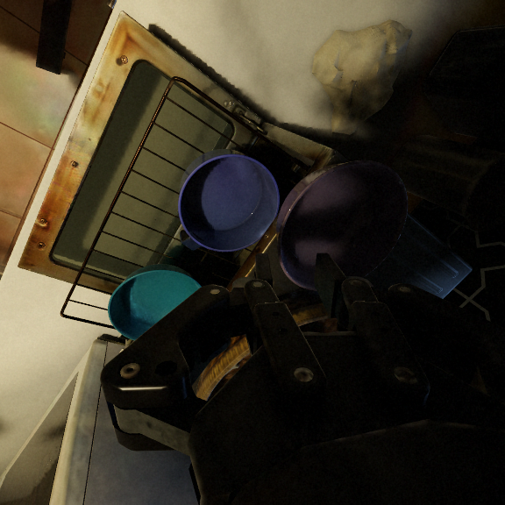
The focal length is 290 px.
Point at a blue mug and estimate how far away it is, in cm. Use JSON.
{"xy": [246, 205], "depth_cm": 35.4}
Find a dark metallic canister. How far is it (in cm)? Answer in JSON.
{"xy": [478, 170], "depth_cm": 42.5}
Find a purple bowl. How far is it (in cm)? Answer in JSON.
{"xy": [369, 193], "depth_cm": 25.8}
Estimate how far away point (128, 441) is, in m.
0.083
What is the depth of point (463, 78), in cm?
43.5
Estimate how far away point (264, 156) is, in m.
0.414
